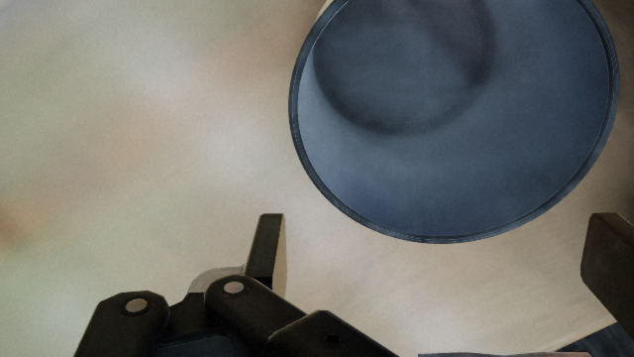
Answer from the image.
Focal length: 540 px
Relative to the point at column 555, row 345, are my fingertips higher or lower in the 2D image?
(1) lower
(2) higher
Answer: 2
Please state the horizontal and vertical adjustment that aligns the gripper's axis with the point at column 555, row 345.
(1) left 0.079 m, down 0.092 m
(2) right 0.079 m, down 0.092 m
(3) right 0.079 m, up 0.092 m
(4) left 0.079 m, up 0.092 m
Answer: 2
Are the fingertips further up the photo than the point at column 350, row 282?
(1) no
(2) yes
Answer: 2
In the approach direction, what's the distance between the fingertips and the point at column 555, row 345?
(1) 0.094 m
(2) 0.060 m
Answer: 2
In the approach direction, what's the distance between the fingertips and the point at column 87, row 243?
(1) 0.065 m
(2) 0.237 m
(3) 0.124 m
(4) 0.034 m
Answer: 1
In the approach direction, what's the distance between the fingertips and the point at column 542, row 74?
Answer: 0.005 m
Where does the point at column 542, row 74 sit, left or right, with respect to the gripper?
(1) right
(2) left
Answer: 1
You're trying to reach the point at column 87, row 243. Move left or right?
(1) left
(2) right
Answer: 1
